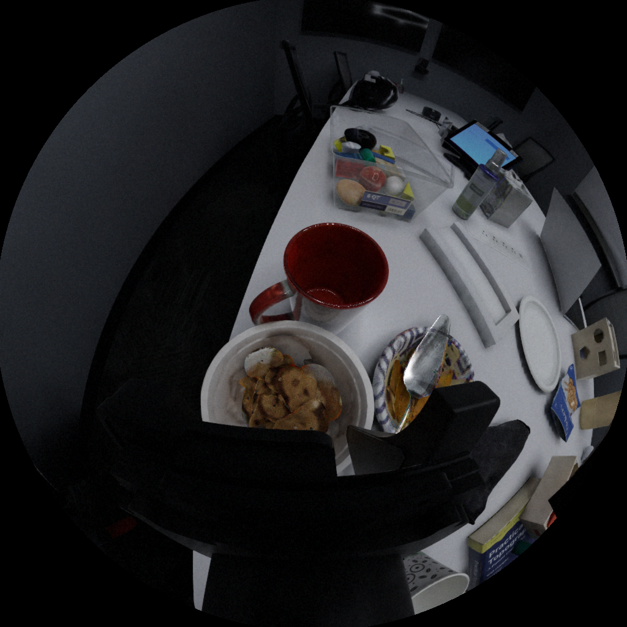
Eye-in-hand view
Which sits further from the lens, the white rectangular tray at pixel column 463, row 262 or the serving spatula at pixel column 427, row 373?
white rectangular tray

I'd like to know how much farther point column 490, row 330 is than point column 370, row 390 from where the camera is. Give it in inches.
3.1

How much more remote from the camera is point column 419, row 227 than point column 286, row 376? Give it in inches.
5.4

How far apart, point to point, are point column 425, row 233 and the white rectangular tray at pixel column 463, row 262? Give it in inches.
3.5

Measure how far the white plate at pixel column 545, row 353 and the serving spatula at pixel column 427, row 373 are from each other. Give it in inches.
15.3

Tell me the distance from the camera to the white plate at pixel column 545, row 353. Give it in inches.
11.1

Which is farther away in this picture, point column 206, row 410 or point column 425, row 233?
point column 425, row 233

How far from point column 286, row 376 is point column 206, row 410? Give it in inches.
3.5

